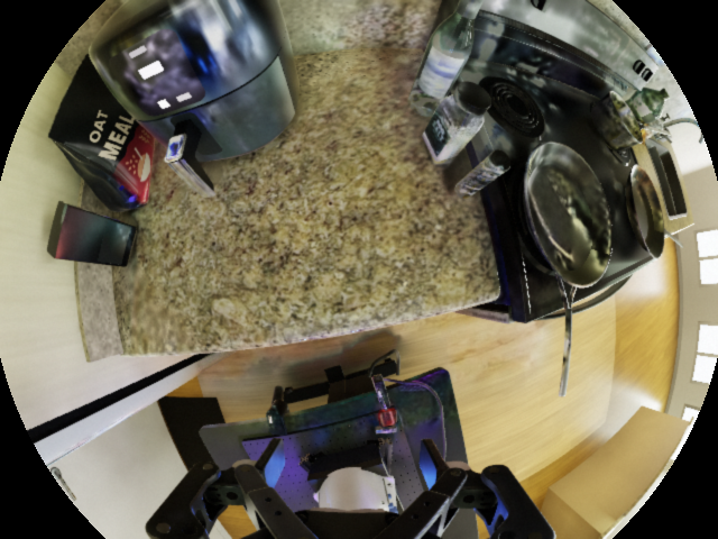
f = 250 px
Operator: Give the depth of the dark carton at x=109, y=239 relative to the camera. Report lengths in centimeters. Answer in JSON.
Robot: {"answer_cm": 29.9}
Operator: Give the depth of the clear bottle at x=450, y=51 relative to the camera. Report lengths in centimeters. Answer in JSON.
Robot: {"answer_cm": 25.8}
Operator: Give the depth of the dark pan at x=551, y=172 relative to the camera. Report lengths in centimeters. Answer in JSON.
Robot: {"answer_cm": 37.1}
Operator: Give the depth of the pot at x=610, y=128 relative to the camera. Report lengths in centimeters. Answer in JSON.
Robot: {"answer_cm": 35.2}
Operator: Give the depth of the small container at x=443, y=138 relative to the camera. Report lengths in centimeters. Answer in JSON.
Robot: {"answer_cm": 36.6}
Operator: Give the depth of the spot at pixel x=288, y=184 relative to the camera. Report lengths in centimeters. Answer in JSON.
Robot: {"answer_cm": 41.0}
Operator: Camera-to-black air fryer at x=213, y=40 range (centimeters)? Answer in JSON.
Robot: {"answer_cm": 15.9}
